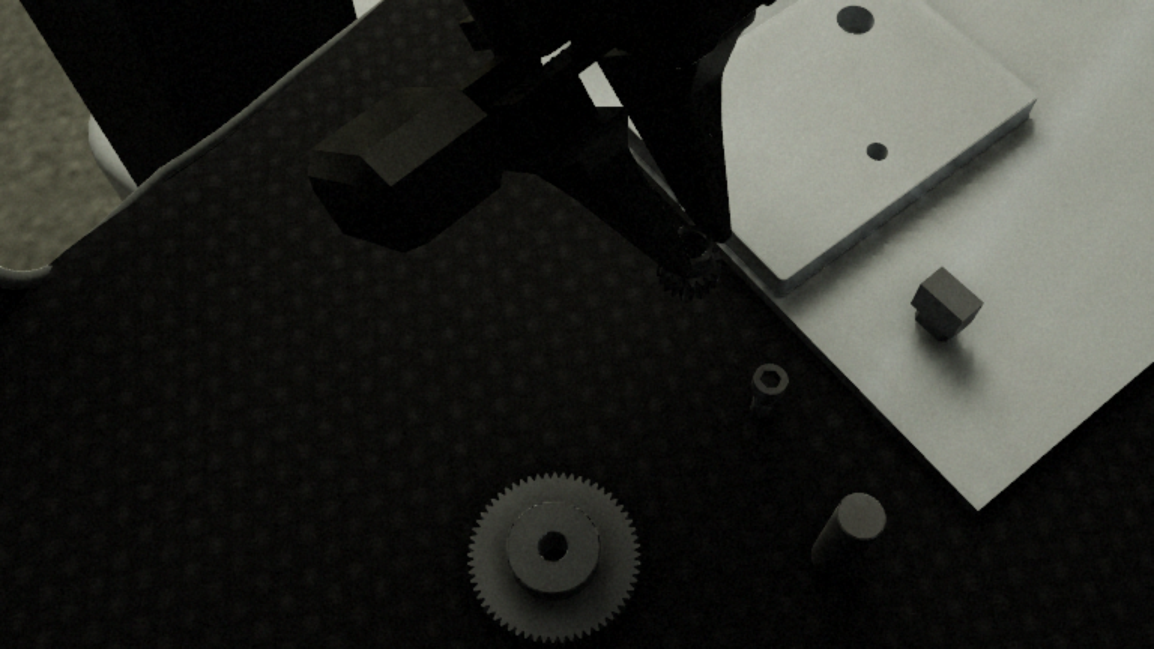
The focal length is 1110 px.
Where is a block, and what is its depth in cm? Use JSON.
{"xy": [945, 307], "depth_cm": 42.0}
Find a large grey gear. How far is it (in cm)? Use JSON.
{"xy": [604, 583], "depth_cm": 39.6}
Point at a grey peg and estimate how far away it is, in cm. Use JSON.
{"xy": [833, 550], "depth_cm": 38.2}
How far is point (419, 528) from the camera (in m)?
0.416
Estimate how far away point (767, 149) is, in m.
0.470
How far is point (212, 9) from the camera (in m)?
0.615
